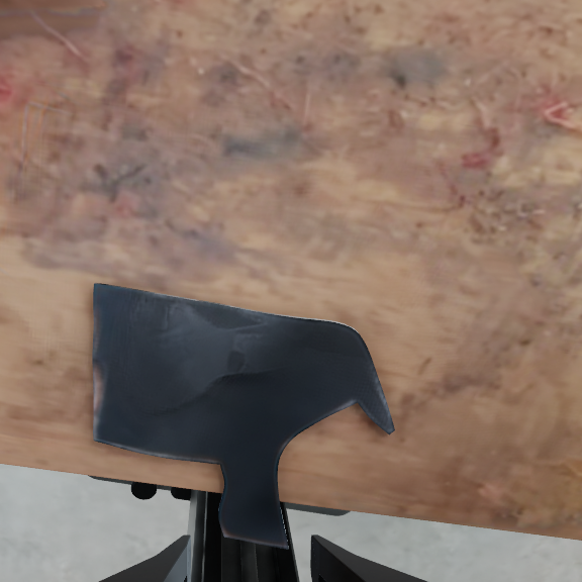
Question: The spot at [531, 429] — left of the gripper or not? True or false?
Answer: false

Question: In the wrist cam, what up/down offset separates the end effector's pointing axis from the spot at [448, 402]?
Answer: up: 0.053 m

Question: By how much should the gripper move forward to bring its tips level with the spot at [484, 521]?
Answer: ~0.016 m

